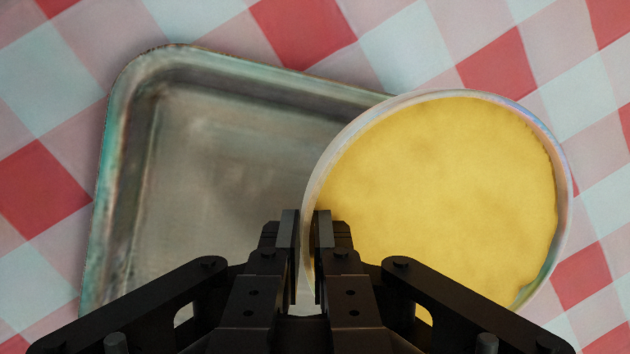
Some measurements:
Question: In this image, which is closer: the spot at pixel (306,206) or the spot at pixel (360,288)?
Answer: The nearer one is the spot at pixel (360,288).

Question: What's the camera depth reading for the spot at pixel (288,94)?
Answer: 248 millimeters, roughly.

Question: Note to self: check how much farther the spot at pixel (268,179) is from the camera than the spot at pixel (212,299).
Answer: Just about 122 millimeters.

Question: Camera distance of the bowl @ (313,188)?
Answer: I'd say 183 millimeters.

